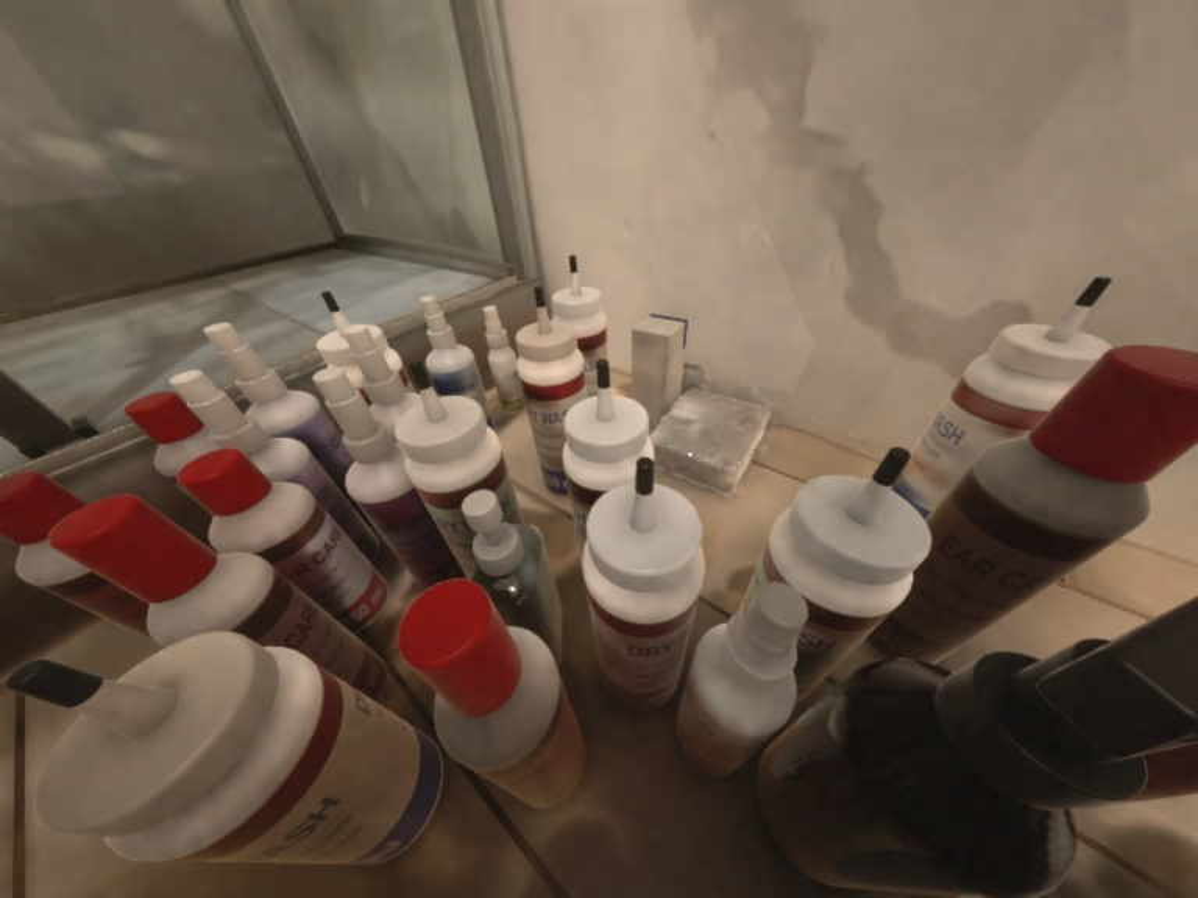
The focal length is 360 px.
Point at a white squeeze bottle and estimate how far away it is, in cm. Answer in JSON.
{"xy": [634, 678], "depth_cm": 18.0}
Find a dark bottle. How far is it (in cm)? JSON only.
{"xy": [871, 738], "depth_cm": 10.2}
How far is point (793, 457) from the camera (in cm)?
36.8
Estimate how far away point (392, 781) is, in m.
0.15
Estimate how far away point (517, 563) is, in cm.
17.9
